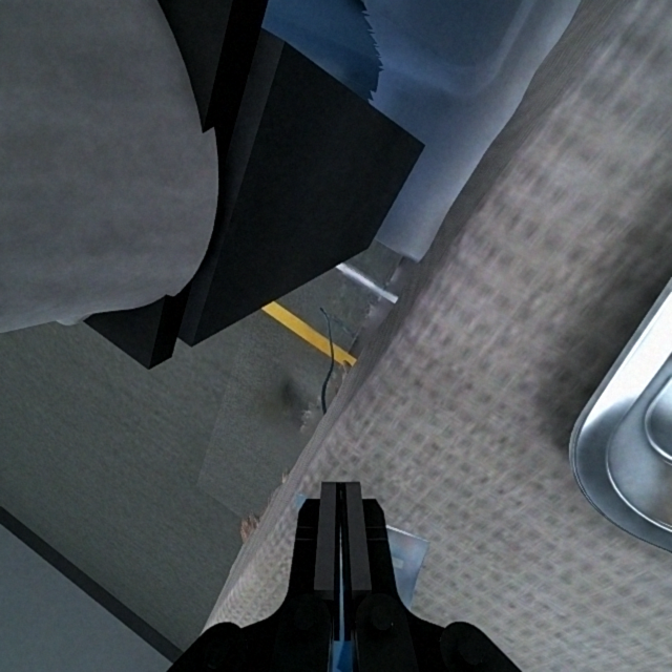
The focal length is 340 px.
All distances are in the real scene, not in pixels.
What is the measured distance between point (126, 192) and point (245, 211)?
54mm

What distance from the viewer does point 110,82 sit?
0.312 ft

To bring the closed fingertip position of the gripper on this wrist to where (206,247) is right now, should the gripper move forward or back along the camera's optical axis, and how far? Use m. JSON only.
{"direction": "forward", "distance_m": 0.025}

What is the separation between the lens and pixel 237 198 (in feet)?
0.465

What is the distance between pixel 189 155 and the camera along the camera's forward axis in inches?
4.62

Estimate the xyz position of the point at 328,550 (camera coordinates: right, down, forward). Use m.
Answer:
(-0.002, 0.059, 0.094)

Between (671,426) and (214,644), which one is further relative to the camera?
(671,426)

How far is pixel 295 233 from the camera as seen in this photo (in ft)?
0.713

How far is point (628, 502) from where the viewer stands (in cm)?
10.8

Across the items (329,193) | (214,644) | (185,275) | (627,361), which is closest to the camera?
(214,644)

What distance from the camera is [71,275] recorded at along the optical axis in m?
0.109

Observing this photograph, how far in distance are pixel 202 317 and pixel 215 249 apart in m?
0.039

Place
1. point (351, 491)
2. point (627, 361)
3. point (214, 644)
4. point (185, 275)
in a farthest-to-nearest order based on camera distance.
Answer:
point (185, 275) > point (351, 491) > point (627, 361) > point (214, 644)

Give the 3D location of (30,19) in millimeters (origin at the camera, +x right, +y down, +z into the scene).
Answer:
(-72, -75, 81)

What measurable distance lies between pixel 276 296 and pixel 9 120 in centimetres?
18.2

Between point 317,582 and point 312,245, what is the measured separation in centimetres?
21.7

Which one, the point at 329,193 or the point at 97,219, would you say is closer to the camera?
the point at 97,219

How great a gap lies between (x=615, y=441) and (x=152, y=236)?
165mm

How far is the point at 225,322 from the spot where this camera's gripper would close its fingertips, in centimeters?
13.0

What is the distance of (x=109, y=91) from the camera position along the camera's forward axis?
0.095m

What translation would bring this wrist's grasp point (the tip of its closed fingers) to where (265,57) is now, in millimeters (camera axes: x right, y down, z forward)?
(-26, -157, 0)

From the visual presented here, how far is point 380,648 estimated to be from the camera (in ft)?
0.241

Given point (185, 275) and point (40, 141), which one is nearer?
point (40, 141)

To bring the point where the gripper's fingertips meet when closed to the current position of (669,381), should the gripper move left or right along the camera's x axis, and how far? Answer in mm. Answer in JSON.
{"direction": "right", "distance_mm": 103}

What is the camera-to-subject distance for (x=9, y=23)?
77mm

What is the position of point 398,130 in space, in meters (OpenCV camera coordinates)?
(0.051, -0.167, 0.278)
